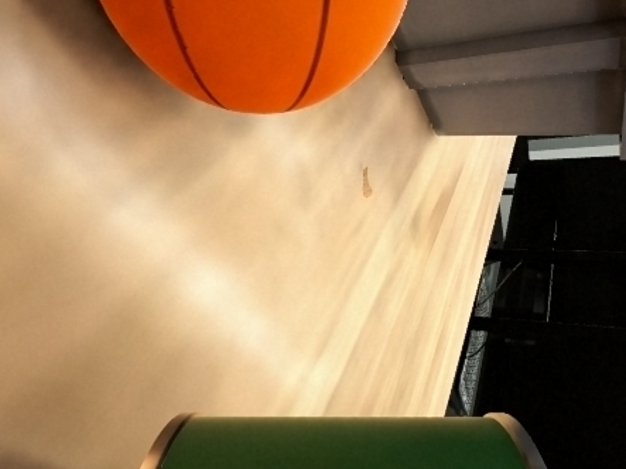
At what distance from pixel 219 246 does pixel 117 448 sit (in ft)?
0.240

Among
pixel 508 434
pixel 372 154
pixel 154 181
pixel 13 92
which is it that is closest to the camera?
pixel 508 434

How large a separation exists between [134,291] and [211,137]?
6.2 centimetres

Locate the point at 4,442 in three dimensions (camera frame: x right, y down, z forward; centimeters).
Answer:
(-7.4, 5.0, 12.3)

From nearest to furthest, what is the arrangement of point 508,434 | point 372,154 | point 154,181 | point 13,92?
1. point 508,434
2. point 13,92
3. point 154,181
4. point 372,154

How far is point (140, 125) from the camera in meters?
0.153

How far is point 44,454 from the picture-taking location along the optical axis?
13.1 centimetres

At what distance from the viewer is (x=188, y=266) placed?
0.563 ft

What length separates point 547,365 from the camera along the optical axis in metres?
1.312

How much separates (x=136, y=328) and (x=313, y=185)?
0.382 feet

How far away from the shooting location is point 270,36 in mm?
105

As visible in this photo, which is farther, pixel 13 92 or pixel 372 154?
pixel 372 154

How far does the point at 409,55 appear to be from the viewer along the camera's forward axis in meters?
0.321

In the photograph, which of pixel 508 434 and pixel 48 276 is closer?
pixel 508 434

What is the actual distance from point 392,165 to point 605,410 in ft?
3.920

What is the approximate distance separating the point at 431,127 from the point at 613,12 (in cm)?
17.0

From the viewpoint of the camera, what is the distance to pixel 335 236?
262mm

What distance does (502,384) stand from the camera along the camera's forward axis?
1327 mm

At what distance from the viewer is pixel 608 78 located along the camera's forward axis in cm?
29.2

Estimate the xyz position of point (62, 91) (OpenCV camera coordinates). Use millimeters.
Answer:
(-66, -38, 132)

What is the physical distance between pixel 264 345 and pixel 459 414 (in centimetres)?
150.4

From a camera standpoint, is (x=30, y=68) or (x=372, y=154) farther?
(x=372, y=154)

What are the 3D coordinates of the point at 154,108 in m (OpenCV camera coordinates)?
(-0.050, -0.041, 0.158)
